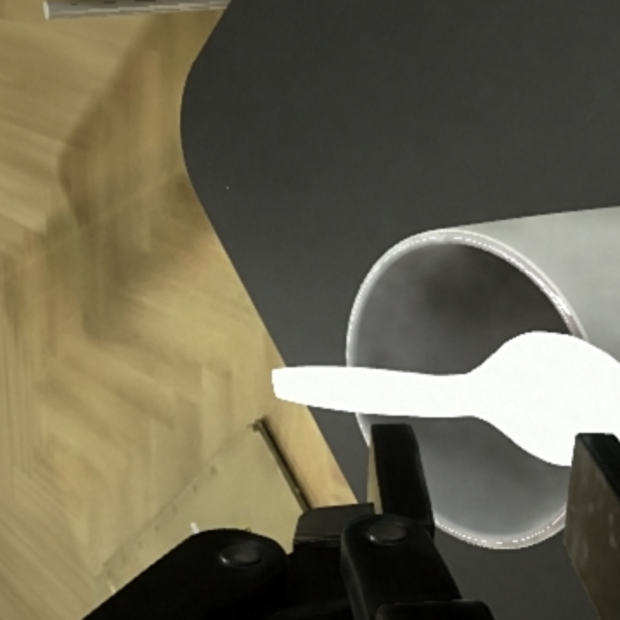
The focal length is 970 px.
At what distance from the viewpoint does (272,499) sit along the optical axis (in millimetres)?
1800

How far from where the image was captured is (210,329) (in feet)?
6.174

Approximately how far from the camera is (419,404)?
0.825 feet

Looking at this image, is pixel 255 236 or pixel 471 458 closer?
pixel 471 458

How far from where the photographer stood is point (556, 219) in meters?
0.263

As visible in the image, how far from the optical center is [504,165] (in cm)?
38.1

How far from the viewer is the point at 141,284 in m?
2.037

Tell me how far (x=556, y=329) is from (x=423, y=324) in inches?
2.58

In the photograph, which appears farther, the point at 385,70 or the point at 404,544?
the point at 385,70

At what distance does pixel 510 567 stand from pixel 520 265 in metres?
0.231

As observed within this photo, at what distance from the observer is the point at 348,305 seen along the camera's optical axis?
46.5cm

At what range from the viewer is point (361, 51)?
1.399 feet

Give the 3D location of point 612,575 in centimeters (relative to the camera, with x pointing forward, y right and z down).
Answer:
(14.2, 4.4, 3.9)

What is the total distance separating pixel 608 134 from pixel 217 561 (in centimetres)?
27.4

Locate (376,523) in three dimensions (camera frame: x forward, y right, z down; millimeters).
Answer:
(124, 8, 27)

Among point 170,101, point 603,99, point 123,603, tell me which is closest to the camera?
point 123,603

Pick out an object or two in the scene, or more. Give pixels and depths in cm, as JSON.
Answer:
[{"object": "white plastic spoon", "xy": [536, 395], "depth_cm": 23.3}]

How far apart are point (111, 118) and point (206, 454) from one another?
0.712 m
